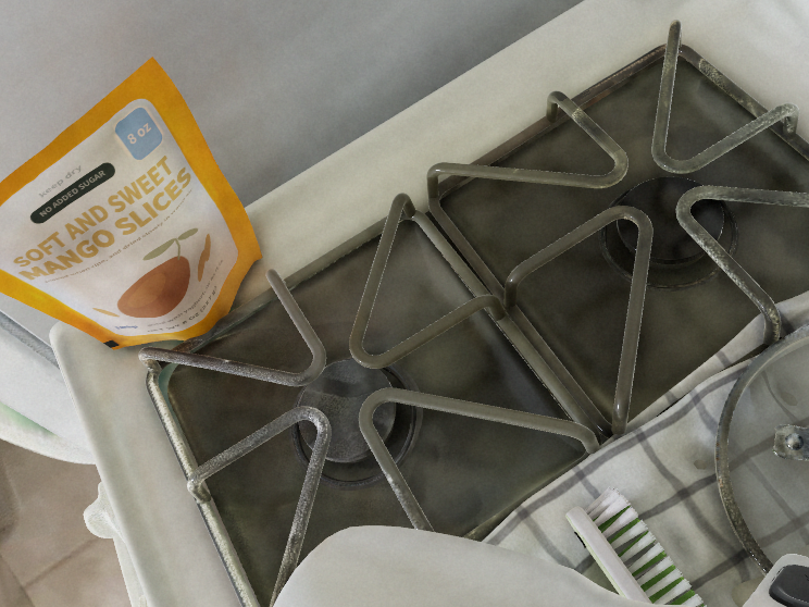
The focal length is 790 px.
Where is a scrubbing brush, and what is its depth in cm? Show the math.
Pixel: (605, 531)
Opposite edges: (611, 581), (659, 544)
Size in the image = sqrt((659 - 611)^2 + (581 - 544)^2) = 61 px
Physical size: about 2.9 cm
Distance = focal length * physical size / size in the image = 790 * 2.9 / 61 = 37.6 cm
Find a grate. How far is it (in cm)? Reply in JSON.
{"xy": [482, 299], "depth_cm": 46.6}
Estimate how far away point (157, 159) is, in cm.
42.4
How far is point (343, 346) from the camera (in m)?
0.532
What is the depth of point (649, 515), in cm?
41.2
